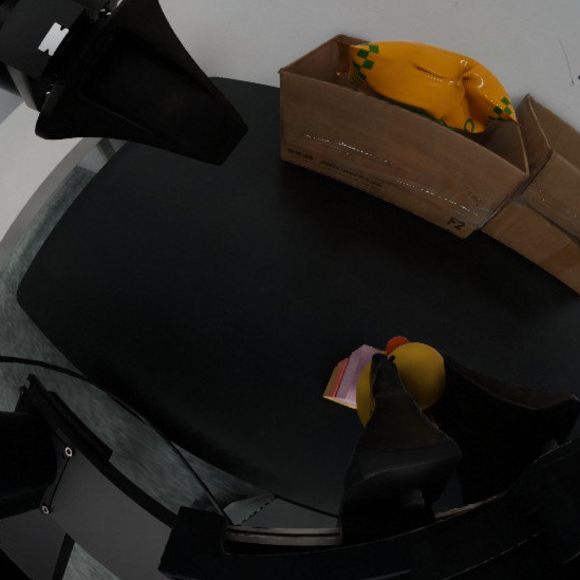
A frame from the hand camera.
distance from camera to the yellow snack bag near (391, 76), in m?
Roughly 0.198 meters.
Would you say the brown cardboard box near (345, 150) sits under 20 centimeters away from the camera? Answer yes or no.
No
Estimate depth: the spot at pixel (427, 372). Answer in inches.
3.6 inches from the camera.
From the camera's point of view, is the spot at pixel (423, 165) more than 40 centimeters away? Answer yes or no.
No
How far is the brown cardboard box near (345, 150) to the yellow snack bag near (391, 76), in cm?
Best guess: 12.3 centimeters.
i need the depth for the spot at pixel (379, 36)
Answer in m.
That's 0.303 meters.
